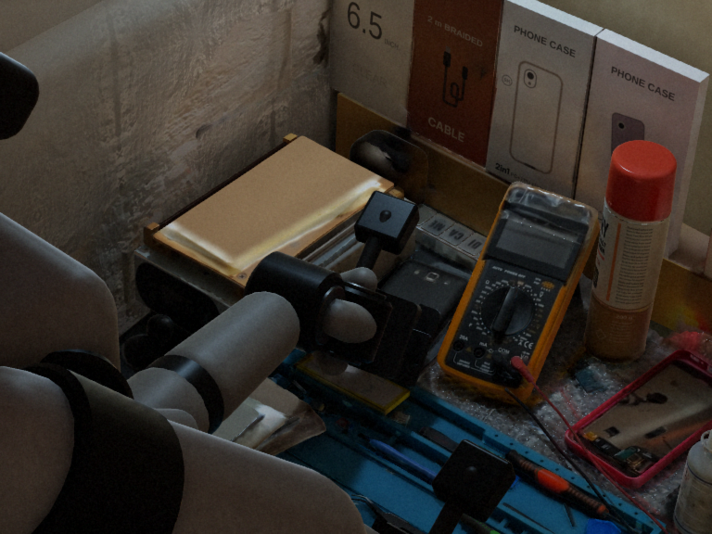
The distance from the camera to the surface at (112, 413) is 3 feet.
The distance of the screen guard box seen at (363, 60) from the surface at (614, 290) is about 1 foot.
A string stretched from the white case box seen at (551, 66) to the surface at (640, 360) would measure 1 foot.
